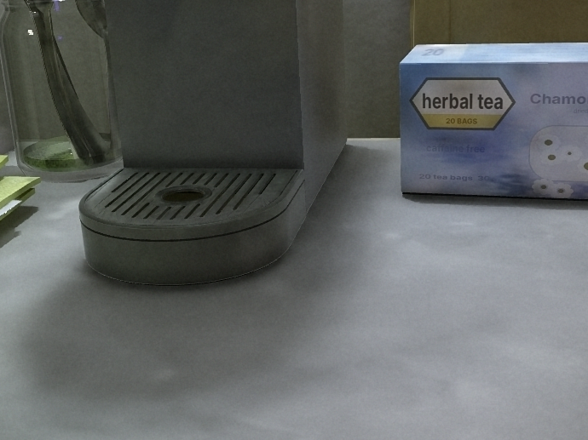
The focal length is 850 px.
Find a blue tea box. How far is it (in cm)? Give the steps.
Location: (473, 102)
Opposite edges: (501, 43), (501, 198)
Apparent size = 198 - 43 = 155 px
Physical size: about 9.6 cm
Distance = focal length * physical size / apparent size = 850 * 9.6 / 155 = 52.6 cm
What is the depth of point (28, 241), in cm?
47.5
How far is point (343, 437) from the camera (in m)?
0.281
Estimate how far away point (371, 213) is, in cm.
48.7
